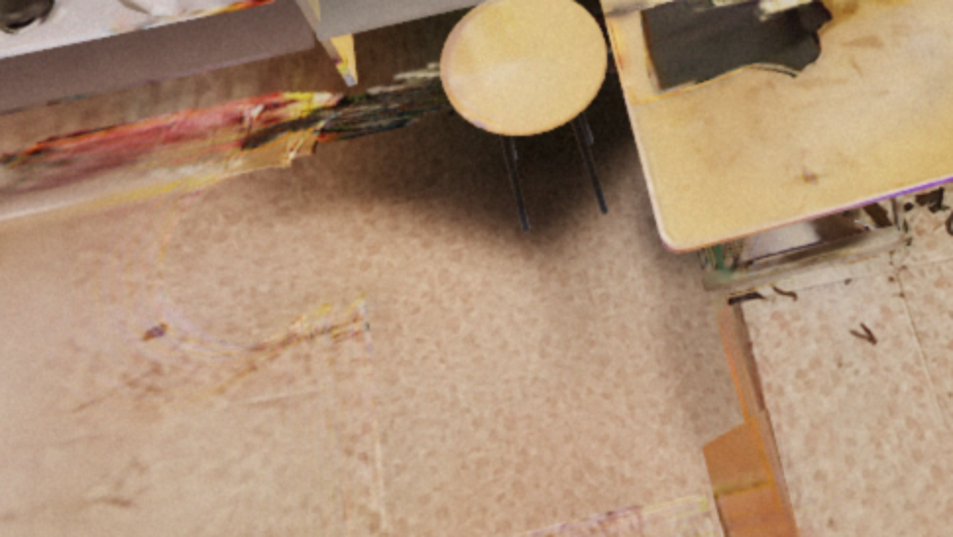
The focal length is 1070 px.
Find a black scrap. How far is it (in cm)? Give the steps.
Pixel: (781, 38)
Opposite edges: (642, 48), (833, 17)
Apparent size = √((833 − 642)² + (48 − 17)²) = 193 px
Physical size ≈ 32.0 cm
Depth = focal length × physical size ÷ apparent size = 1070 × 32.0 ÷ 193 = 177.4 cm
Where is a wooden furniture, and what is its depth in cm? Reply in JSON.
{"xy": [714, 176], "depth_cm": 168.2}
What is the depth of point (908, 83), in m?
1.719
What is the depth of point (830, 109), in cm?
171.5
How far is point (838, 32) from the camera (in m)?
1.781
